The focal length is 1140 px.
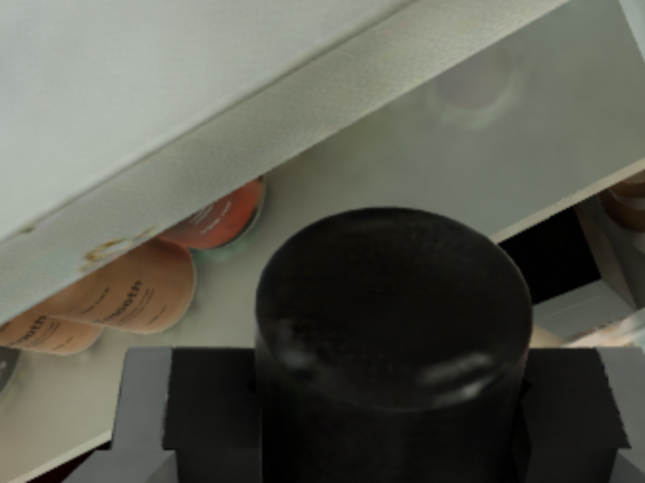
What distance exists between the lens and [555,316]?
0.785 metres

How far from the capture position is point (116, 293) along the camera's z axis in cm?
54.6

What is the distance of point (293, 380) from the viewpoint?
0.337 ft

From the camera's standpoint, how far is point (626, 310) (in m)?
0.853

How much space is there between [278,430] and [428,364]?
0.018m

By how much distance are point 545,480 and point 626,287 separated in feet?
2.559

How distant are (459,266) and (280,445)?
0.082 feet

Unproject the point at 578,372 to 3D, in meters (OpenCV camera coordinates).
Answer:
(0.026, 0.014, 0.118)

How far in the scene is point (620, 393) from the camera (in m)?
0.115

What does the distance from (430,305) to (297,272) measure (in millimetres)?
13

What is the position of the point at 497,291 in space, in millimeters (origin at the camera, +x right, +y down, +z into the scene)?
(17, 5, 109)

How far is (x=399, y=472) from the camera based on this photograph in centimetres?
10.6

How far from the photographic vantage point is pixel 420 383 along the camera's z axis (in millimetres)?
100

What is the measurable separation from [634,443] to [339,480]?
0.029 meters

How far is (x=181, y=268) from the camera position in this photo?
596 mm

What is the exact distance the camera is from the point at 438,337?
10.4cm

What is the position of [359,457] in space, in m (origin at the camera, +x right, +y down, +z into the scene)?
(0.003, 0.020, 0.105)

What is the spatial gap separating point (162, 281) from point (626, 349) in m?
0.470
